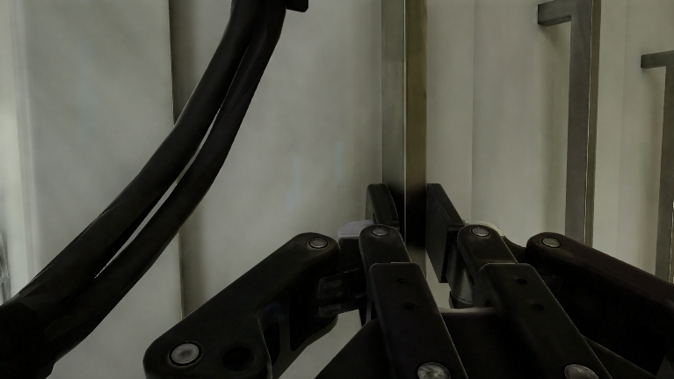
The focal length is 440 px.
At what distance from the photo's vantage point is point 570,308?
0.127m

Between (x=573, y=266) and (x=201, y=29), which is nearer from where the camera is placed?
(x=573, y=266)

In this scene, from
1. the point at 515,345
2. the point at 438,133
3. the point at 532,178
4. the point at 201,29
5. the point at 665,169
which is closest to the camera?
the point at 515,345

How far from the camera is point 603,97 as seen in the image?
1.137 feet

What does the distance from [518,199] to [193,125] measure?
0.774ft

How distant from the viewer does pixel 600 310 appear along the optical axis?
12.0 centimetres

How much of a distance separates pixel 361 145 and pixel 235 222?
0.064 m

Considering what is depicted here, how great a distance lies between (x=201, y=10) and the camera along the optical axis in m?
0.141

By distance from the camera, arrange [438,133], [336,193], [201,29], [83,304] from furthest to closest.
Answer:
[438,133] → [336,193] → [201,29] → [83,304]

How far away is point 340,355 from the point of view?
88 mm

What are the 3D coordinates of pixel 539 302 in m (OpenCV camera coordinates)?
(0.042, 0.024, 0.092)

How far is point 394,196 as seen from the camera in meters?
0.162

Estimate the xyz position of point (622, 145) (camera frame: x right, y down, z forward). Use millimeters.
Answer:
(266, -41, 409)

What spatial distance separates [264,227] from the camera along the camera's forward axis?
0.160 meters

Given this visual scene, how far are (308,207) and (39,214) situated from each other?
0.089 metres

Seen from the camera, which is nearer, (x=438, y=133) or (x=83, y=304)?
(x=83, y=304)

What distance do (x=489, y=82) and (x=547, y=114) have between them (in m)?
0.071

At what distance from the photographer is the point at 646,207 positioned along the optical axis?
45.8 cm

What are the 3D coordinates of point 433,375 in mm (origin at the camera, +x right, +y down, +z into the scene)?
(16, 31, 72)

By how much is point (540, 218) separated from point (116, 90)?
26.8 cm

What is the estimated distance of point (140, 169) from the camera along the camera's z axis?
0.124m

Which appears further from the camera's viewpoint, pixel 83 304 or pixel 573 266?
pixel 573 266
